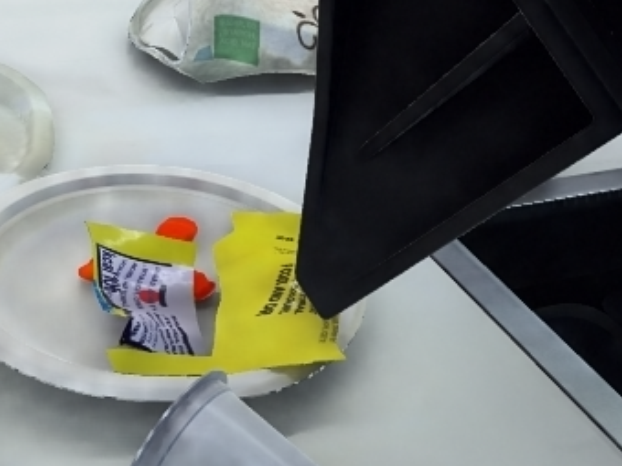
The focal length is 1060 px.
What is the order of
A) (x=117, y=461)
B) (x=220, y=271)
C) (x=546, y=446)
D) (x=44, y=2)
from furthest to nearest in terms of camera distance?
1. (x=44, y=2)
2. (x=220, y=271)
3. (x=546, y=446)
4. (x=117, y=461)

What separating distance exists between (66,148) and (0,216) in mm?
89

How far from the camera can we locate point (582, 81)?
0.173 meters

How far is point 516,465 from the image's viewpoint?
1.107 feet

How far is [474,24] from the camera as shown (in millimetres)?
196

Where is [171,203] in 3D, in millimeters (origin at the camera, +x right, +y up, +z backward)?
(-57, 12, -431)

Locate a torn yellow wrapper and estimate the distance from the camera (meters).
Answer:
(125, 276), 0.372 meters

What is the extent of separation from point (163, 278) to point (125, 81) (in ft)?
0.639

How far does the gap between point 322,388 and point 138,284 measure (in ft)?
0.249

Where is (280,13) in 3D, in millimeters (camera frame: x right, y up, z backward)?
(-16, 110, -540)

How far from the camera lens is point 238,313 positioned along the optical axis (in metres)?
0.357

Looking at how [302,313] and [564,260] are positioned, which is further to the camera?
[564,260]

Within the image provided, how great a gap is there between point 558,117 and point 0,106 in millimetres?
364

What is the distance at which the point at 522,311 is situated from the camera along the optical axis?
1.344 feet

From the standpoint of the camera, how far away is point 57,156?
0.469m

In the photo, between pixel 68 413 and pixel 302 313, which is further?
pixel 302 313

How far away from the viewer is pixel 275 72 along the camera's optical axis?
553 millimetres

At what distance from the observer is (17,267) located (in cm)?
38.5
